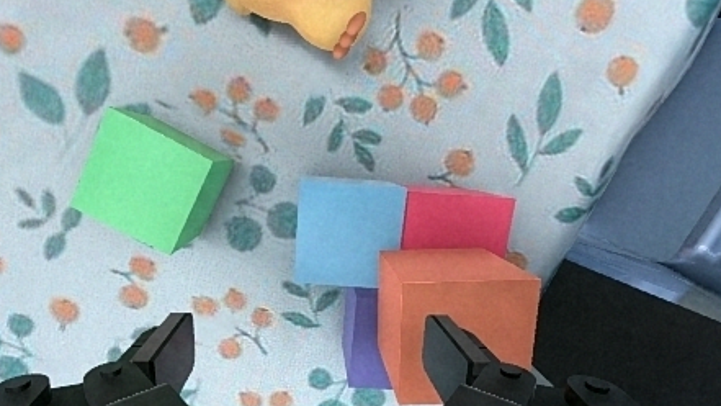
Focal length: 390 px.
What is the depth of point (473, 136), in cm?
31.1
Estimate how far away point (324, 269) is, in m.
0.26
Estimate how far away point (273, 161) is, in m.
0.32
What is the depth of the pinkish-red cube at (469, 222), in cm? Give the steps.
True span ≈ 7.1 cm
Opposite edges: (404, 216), (509, 226)
Apparent span = √((509 - 404)² + (226 - 216)²) = 105 px
Depth = focal length · true span / apparent span = 390 · 7.1 / 105 = 26.4 cm
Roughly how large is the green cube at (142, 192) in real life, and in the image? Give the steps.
True span ≈ 8.3 cm
Opposite edges: (123, 232), (174, 128)
Apparent span = √((174 - 123)² + (232 - 128)²) = 116 px
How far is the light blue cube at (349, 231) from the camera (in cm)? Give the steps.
True span ≈ 7.4 cm
Opposite edges: (346, 286), (353, 178)
Apparent span = √((353 - 346)² + (286 - 178)²) = 108 px
Depth = focal length · true span / apparent span = 390 · 7.4 / 108 = 26.7 cm
